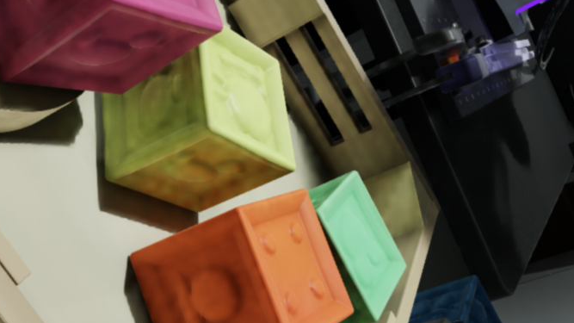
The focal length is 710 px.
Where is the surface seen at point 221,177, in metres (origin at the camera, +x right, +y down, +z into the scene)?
(-0.026, 0.006, 0.288)

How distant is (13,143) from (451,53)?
42.0 centimetres

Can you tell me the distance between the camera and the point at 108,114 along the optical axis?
280 mm

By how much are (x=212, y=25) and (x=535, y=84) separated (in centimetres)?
91.2

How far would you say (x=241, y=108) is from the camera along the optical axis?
26.8 cm

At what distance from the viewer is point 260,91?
290 millimetres

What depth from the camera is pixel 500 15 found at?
2.344 feet

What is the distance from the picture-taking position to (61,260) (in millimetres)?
239

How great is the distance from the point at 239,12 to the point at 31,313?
0.26 meters

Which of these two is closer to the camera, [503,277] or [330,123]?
[330,123]

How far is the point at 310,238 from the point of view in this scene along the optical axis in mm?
279

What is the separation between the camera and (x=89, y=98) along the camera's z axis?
280 mm

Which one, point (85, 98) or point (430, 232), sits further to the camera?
point (430, 232)

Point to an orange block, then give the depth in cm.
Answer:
(238, 297), 24.6 cm

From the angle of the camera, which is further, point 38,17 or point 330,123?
point 330,123

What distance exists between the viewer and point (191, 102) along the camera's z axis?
0.850 feet

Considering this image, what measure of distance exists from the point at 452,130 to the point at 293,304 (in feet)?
1.24

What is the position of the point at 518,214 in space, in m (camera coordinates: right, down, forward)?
(0.219, 0.051, 0.673)
